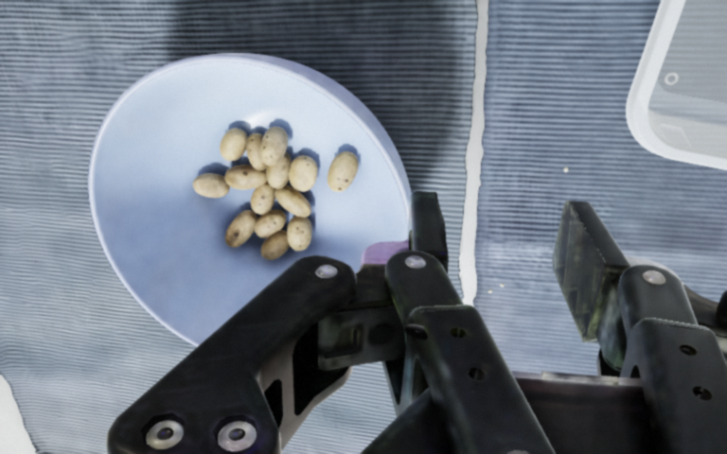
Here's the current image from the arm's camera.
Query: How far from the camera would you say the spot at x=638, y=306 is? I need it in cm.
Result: Around 11.3 centimetres.
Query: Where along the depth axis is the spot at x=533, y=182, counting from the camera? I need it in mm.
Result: Estimated at 302 millimetres.
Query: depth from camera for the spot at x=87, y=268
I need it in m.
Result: About 0.388 metres.
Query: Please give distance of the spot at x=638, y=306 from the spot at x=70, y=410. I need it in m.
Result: Roughly 0.454 metres.
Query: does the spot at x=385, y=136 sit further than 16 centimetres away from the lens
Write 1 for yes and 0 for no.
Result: 1
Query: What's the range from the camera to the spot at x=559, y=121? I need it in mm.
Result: Estimated at 286 millimetres.
